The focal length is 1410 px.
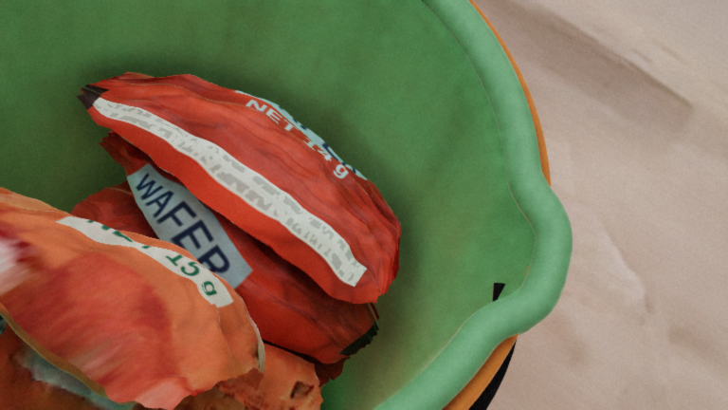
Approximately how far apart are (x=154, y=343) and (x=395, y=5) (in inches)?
4.00

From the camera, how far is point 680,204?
0.490 m

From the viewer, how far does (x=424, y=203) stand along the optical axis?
1.160 feet

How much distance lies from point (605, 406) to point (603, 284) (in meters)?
0.045

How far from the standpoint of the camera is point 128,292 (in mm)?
306

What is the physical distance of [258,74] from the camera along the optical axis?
0.379 meters

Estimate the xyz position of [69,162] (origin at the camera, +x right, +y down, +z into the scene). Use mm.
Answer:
(-83, -12, 397)

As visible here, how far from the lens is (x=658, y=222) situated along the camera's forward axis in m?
0.485

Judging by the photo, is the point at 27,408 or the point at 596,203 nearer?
the point at 27,408

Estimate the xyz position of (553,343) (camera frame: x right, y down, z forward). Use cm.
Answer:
(6.1, 4.4, 45.3)

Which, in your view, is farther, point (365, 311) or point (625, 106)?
point (625, 106)

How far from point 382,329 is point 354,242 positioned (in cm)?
4.3

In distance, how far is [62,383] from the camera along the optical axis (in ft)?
1.116

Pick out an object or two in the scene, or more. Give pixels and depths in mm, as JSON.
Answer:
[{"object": "orange candy", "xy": [68, 290], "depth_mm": 307}, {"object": "red candy", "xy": [199, 142], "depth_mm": 352}]

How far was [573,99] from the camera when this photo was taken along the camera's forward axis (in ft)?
1.670

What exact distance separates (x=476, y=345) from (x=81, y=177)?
0.166 metres

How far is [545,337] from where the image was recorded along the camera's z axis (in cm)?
45.3

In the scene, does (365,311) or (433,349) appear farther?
(365,311)
